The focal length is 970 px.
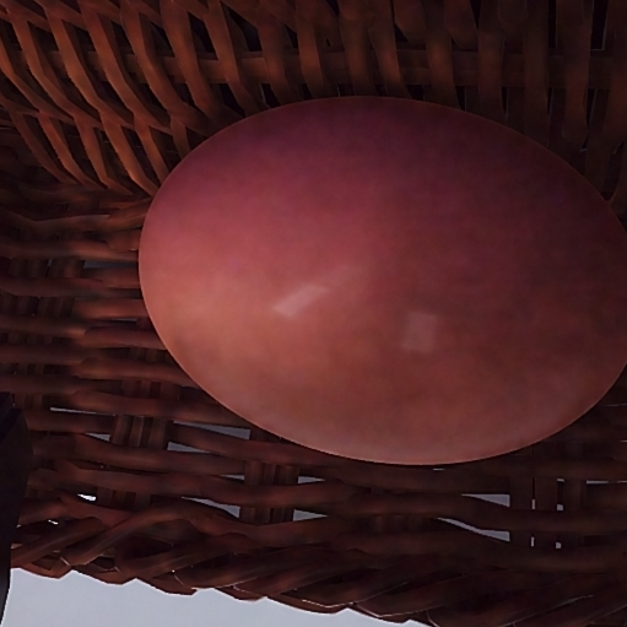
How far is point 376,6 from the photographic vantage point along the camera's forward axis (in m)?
0.111

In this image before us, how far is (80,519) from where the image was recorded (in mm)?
148

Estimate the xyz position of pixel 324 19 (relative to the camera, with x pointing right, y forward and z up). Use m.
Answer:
(0.001, 0.110, 0.034)

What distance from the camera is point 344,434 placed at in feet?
0.348

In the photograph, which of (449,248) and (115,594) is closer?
(449,248)

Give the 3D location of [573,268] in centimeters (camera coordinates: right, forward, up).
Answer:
(2.7, 10.0, 0.5)

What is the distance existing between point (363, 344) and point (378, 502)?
0.162 ft

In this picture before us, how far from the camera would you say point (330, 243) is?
9.8 centimetres

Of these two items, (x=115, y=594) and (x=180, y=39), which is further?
(x=115, y=594)

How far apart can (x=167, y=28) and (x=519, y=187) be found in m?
0.046

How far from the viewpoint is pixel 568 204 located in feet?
0.335

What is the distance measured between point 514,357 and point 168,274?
0.039 metres

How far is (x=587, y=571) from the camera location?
0.134m

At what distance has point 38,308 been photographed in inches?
6.04

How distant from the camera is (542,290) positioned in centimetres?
9.8

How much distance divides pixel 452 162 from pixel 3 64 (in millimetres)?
62

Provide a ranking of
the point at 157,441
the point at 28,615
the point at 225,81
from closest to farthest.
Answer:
the point at 225,81 < the point at 157,441 < the point at 28,615

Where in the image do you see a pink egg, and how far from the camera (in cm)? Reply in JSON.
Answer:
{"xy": [260, 259], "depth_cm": 10.0}
